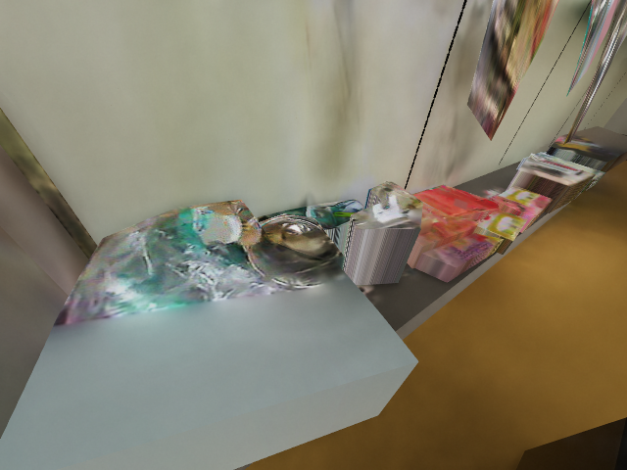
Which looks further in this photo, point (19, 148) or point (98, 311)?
point (19, 148)

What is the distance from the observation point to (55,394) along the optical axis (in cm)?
19.2

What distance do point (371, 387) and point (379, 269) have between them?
1.087ft

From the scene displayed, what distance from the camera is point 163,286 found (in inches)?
11.40

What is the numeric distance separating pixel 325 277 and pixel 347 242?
0.22 meters

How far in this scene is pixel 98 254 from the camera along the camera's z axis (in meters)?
0.31

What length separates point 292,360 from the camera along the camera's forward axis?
0.24 metres

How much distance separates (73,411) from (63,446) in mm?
22

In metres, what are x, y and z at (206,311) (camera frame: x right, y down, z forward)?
(-0.129, 0.093, 0.270)

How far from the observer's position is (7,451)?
16.4 centimetres

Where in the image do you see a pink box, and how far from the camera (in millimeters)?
(516, 206), 855 millimeters

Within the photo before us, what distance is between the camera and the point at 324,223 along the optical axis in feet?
1.86

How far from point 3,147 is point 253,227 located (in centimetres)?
32.0

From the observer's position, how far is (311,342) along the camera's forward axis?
25.4 cm

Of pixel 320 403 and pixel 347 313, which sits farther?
pixel 347 313

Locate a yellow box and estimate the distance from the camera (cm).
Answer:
[506,226], 75.6 cm

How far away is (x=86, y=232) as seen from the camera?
37.6 centimetres

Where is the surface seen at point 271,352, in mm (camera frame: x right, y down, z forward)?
(-45, 126, 241)

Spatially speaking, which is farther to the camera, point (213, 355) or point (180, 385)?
point (213, 355)
